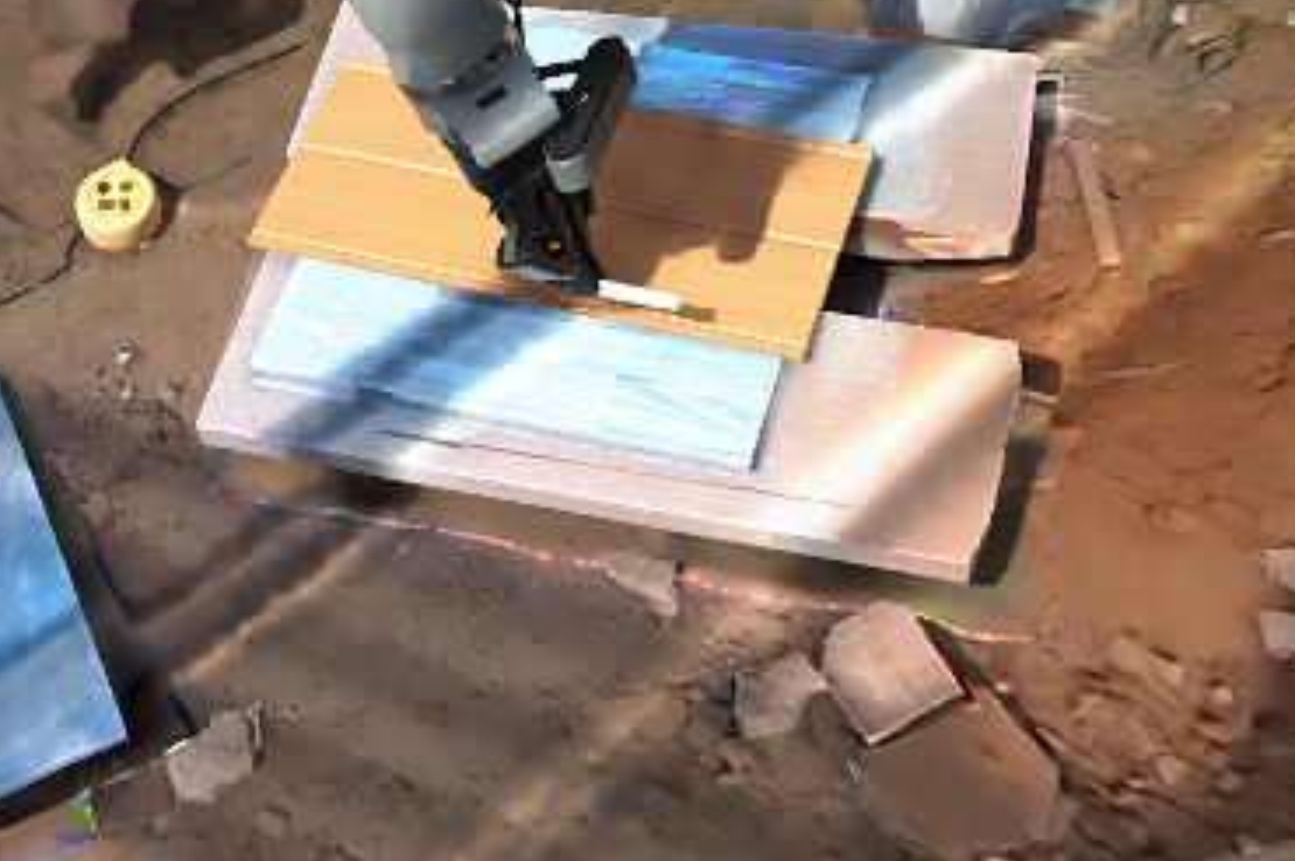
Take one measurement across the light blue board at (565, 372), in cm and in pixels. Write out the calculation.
Real size: about 39.6 cm
Opposite edges: (273, 311), (765, 414)
Apparent size = sqrt((765 - 273)^2 + (414 - 311)^2) = 503 px
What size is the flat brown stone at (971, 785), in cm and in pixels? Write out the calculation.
Real size: about 12.4 cm
Opposite edges: (887, 829), (1042, 749)
Apparent size = sqrt((1042 - 887)^2 + (829 - 749)^2) = 174 px
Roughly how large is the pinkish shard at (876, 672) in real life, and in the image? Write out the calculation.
Real size: about 7.3 cm
Opposite edges: (842, 696), (927, 639)
Apparent size = sqrt((927 - 842)^2 + (696 - 639)^2) = 102 px
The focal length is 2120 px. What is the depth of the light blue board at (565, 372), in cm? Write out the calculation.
Depth = focal length * real size / apparent size = 2120 * 39.6 / 503 = 166.9 cm
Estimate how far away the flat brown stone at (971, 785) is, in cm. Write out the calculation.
Depth = focal length * real size / apparent size = 2120 * 12.4 / 174 = 151.1 cm
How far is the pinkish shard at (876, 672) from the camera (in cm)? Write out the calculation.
Depth = focal length * real size / apparent size = 2120 * 7.3 / 102 = 151.7 cm
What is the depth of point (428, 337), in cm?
163.9
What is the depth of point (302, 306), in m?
1.675
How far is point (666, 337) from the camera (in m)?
1.608
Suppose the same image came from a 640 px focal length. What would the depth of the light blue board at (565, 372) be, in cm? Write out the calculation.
Depth = focal length * real size / apparent size = 640 * 39.6 / 503 = 50.4 cm
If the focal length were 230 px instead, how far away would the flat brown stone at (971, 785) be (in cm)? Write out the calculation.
Depth = focal length * real size / apparent size = 230 * 12.4 / 174 = 16.4 cm
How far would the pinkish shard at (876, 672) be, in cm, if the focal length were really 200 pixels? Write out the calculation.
Depth = focal length * real size / apparent size = 200 * 7.3 / 102 = 14.3 cm
